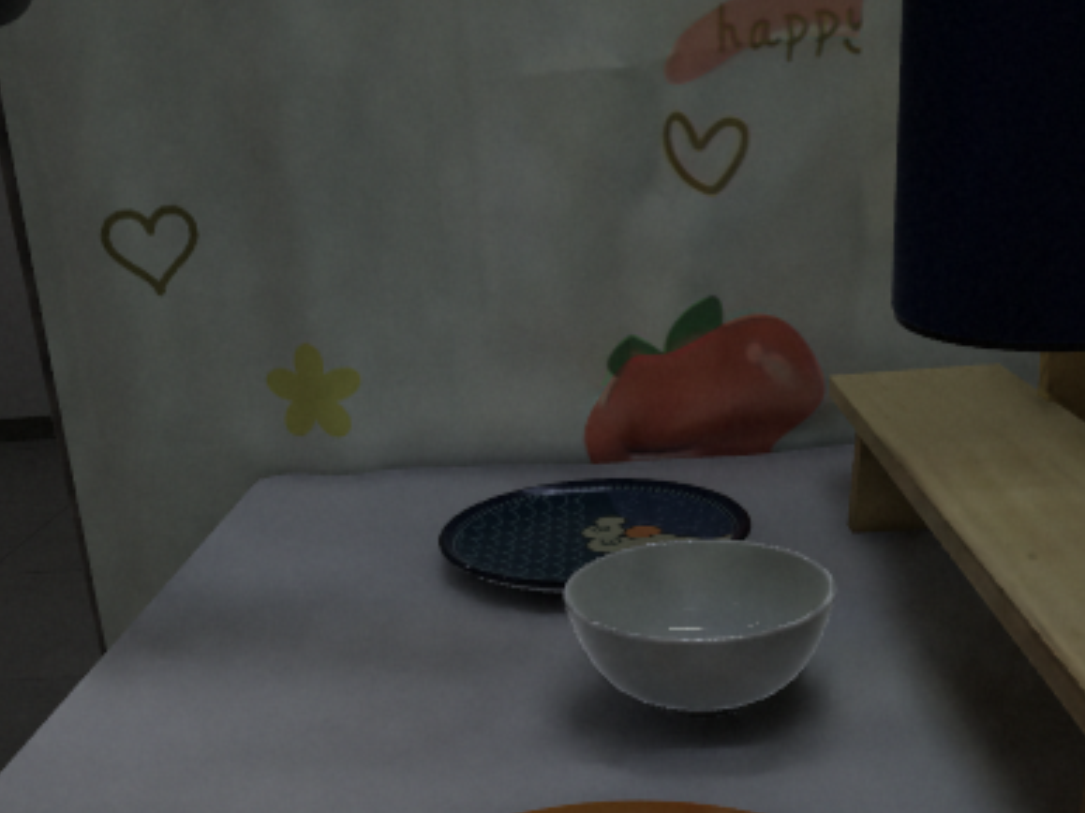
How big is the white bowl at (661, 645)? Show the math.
Real size ≈ 9.8 cm
Edges: (573, 628), (823, 628)
Apparent size = 823 − 573 = 250 px
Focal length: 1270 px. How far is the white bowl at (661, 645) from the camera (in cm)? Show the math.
Depth = focal length × real size ÷ apparent size = 1270 × 9.8 ÷ 250 = 49.8 cm
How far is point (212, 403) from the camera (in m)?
0.912
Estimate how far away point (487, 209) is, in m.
0.836
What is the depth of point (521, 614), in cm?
64.1
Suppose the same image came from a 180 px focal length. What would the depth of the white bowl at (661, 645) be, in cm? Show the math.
Depth = focal length × real size ÷ apparent size = 180 × 9.8 ÷ 250 = 7.1 cm
